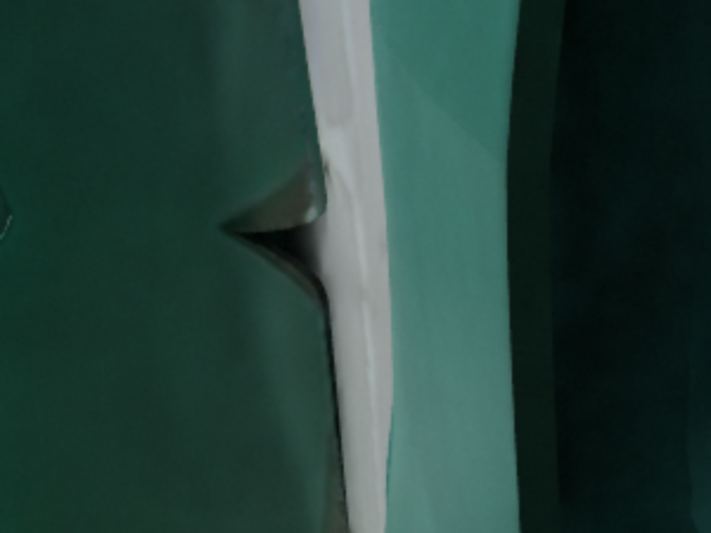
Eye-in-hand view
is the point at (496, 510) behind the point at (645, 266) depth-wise no
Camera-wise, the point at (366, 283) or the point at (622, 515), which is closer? point at (622, 515)
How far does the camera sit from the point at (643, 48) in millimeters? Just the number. 97
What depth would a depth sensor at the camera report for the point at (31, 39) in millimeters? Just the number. 190
